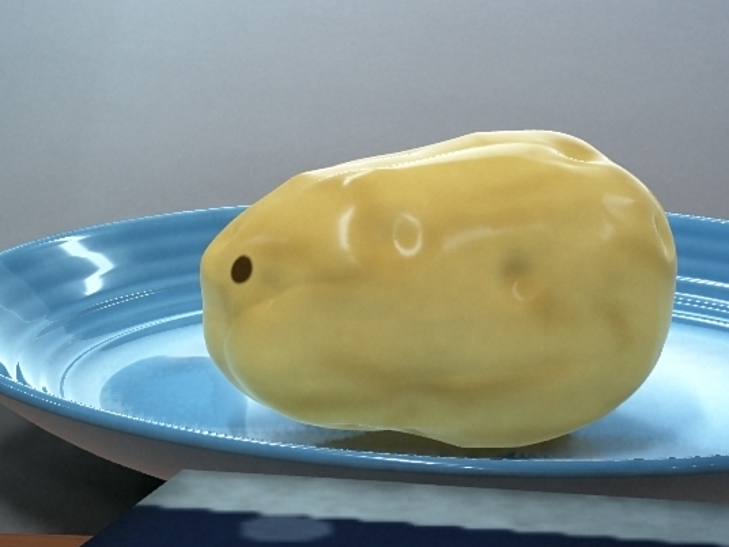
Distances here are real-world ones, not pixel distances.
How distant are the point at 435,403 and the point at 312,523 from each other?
26.5cm

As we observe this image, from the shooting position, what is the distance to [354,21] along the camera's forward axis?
113.7 centimetres

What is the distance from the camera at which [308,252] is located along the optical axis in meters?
0.561

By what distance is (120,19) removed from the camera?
1126 millimetres

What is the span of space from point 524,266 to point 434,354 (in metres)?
0.023

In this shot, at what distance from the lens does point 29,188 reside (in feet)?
2.748

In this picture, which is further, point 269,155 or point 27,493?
point 269,155

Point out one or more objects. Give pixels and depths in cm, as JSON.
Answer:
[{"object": "yellow potato", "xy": [381, 278], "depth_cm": 55.9}]

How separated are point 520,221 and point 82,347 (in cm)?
9.5

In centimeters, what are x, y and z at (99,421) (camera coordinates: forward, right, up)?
(51.7, -4.1, -2.3)

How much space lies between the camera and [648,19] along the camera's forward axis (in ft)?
3.801

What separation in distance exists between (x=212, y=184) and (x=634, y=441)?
0.890 feet

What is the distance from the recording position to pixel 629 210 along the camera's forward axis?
1.904ft

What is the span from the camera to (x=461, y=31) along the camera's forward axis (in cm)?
111.9

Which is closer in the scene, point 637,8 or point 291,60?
point 291,60

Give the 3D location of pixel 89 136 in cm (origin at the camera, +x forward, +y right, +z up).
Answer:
(91.0, -7.6, 3.8)

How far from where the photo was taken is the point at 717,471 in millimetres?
501

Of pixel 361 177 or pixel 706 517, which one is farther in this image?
pixel 361 177
